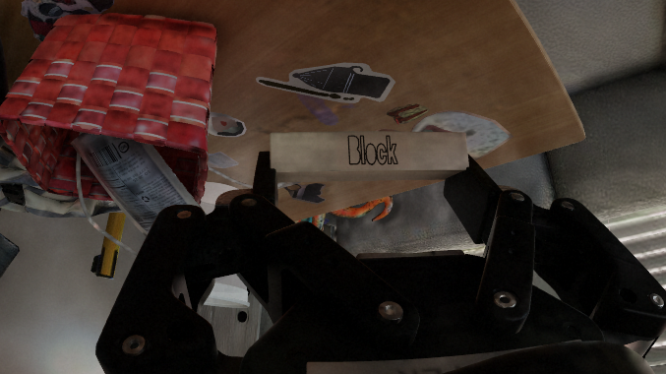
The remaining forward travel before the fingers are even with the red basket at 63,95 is 4 centimeters.
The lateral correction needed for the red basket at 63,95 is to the left.
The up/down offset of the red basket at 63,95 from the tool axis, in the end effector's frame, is 2 centimeters up.
